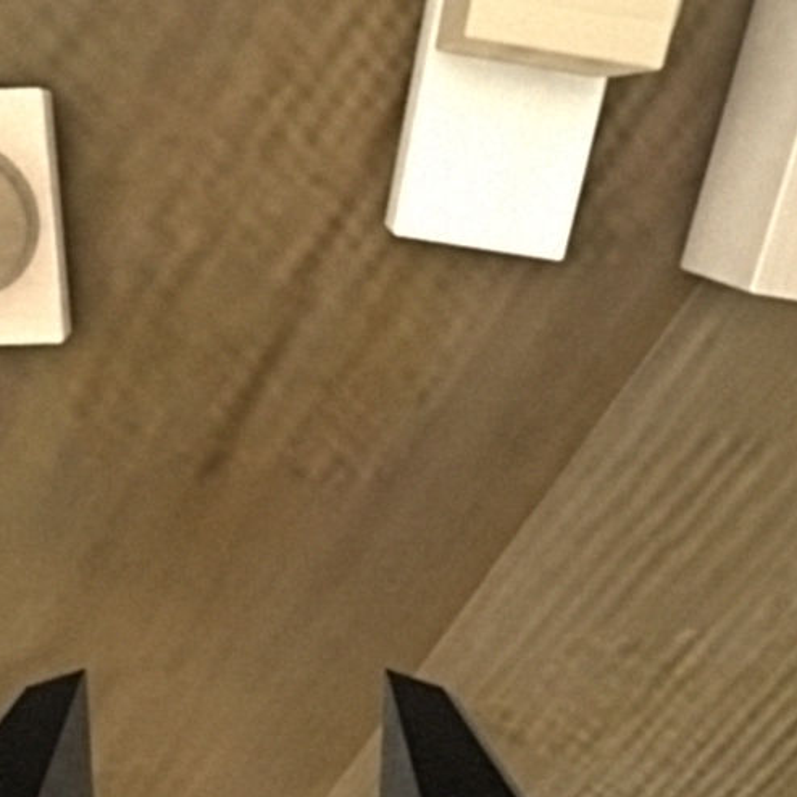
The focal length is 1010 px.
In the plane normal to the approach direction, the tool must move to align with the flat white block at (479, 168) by 3.9 cm right and 8.4 cm up.
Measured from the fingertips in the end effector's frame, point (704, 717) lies 10.0 cm right, 3.2 cm down and 6.0 cm forward.
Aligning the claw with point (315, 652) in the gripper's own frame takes 1.4 cm right and 1.6 cm down.
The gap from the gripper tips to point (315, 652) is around 6.4 cm.
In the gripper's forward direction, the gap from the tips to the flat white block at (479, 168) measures 4.4 cm.
